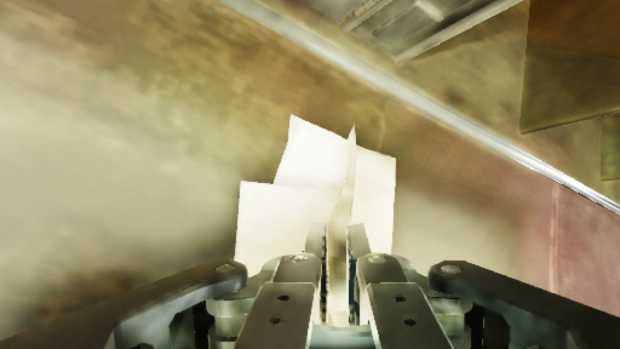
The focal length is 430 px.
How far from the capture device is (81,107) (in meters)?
0.180

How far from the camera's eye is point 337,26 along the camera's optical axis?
0.241 meters

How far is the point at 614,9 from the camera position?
0.274 metres

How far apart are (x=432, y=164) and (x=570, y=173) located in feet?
0.484

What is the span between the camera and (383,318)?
3.09 inches

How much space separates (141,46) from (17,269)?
101 millimetres

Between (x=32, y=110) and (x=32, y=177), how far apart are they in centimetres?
2.6

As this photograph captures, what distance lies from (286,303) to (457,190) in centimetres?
22.0

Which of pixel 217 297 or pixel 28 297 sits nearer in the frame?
pixel 217 297

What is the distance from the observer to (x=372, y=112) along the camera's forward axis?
9.97 inches

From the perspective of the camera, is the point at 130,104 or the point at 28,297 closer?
the point at 28,297

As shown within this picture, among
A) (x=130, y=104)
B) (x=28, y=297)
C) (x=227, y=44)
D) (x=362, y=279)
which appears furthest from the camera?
(x=227, y=44)

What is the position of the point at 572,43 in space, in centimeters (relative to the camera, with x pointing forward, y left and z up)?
(29.5, -18.6, 9.3)

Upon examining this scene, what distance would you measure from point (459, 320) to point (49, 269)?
0.484 ft

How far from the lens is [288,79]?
22.8 centimetres

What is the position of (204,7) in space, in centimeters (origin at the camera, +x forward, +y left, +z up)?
(21.0, 5.1, 8.0)

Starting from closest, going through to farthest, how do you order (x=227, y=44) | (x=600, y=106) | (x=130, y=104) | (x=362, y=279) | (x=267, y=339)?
1. (x=267, y=339)
2. (x=362, y=279)
3. (x=130, y=104)
4. (x=227, y=44)
5. (x=600, y=106)

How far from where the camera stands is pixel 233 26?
0.217 m

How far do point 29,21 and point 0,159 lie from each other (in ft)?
0.182

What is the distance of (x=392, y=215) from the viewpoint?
0.246 metres

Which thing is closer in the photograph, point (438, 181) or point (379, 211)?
point (379, 211)

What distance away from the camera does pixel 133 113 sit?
0.189 meters

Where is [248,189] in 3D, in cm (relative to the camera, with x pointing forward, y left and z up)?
(20.5, 2.8, -0.7)
